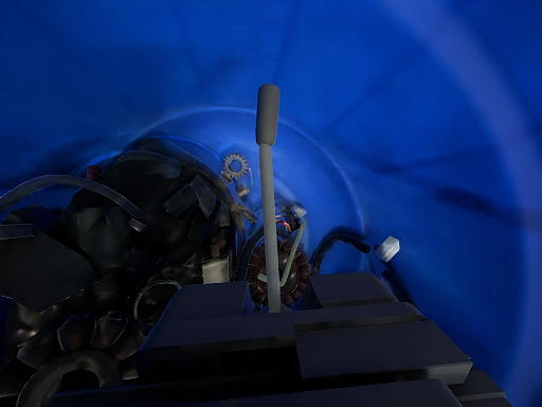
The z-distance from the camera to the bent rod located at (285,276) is 0.266 m.
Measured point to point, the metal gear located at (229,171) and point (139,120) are 0.132 m apart.
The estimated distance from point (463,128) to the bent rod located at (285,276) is 0.244 m.
